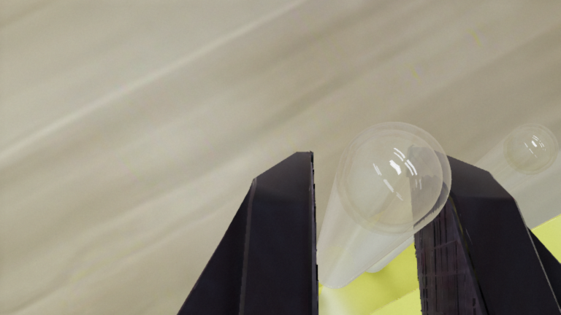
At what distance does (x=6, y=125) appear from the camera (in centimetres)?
34.9

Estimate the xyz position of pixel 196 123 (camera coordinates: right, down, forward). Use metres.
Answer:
(-0.045, -0.018, 0.347)

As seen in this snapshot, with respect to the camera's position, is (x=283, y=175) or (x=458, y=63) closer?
(x=283, y=175)

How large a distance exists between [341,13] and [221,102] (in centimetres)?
8.3

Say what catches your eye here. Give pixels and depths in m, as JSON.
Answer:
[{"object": "clear test tube", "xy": [368, 191], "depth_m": 0.073}]

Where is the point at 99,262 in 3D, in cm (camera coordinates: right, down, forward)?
(-9.1, 5.3, 32.9)

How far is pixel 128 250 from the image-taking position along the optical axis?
331 millimetres

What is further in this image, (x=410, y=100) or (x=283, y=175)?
(x=410, y=100)

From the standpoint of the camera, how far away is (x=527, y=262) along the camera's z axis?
66 mm

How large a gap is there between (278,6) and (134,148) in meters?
0.111

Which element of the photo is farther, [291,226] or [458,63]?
[458,63]

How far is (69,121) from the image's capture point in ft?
1.144

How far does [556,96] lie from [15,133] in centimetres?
28.7

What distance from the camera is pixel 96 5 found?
366 mm

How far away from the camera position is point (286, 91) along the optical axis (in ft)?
1.149

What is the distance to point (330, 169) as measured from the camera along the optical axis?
0.339 m

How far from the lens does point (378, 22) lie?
1.178ft
